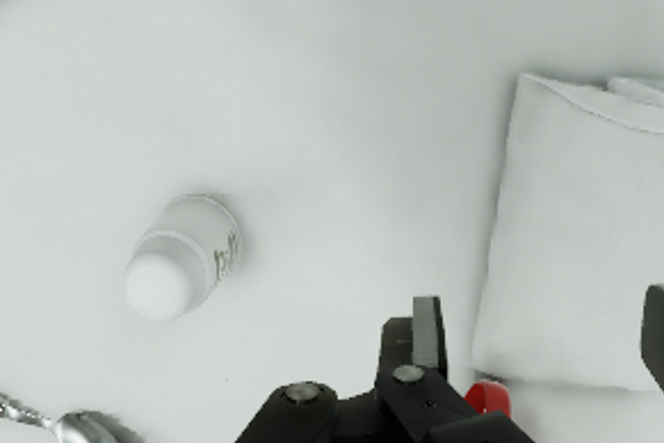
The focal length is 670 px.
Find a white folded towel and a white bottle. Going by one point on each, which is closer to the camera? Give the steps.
White folded towel: at (580, 151), depth ~ 29.8 cm
White bottle: at (179, 245), depth ~ 25.1 cm
Depths: 25.1 < 29.8
Answer: white bottle
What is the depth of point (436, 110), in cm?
30.2
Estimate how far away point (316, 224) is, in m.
0.309
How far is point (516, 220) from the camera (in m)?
0.304
